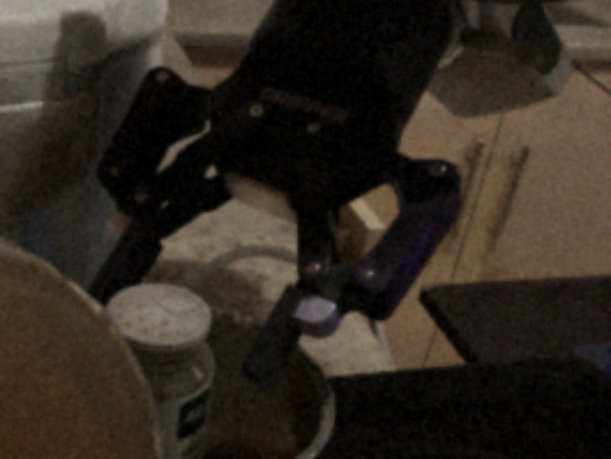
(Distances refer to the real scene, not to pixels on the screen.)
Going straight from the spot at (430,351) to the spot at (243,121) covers 55.1in.
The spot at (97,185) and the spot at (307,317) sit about 5.9in from each other.
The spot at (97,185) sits 15.4in from the camera.
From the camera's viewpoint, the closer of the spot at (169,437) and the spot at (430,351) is the spot at (169,437).
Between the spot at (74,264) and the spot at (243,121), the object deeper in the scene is the spot at (74,264).
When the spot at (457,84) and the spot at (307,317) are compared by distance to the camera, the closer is the spot at (307,317).
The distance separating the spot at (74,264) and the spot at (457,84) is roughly 8.0in.
